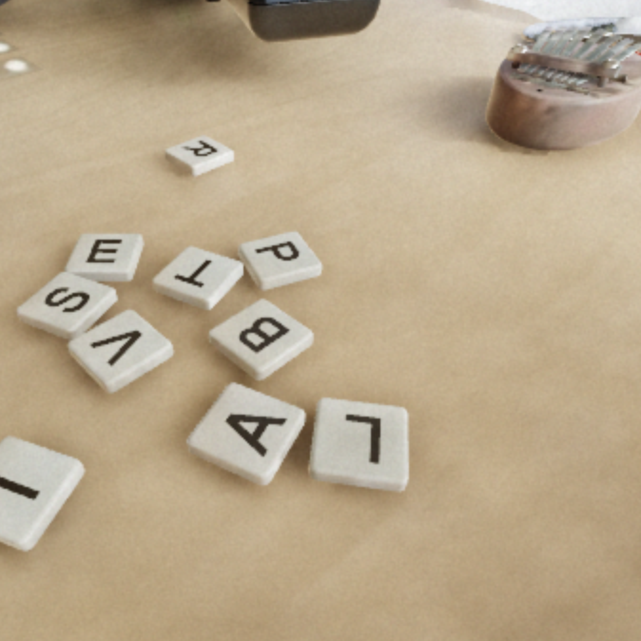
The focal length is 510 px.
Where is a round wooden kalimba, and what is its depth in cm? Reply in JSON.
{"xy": [563, 88], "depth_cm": 17.9}
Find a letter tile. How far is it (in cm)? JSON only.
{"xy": [259, 326], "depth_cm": 12.6}
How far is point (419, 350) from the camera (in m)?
0.125
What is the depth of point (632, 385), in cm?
11.6
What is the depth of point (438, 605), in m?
0.086
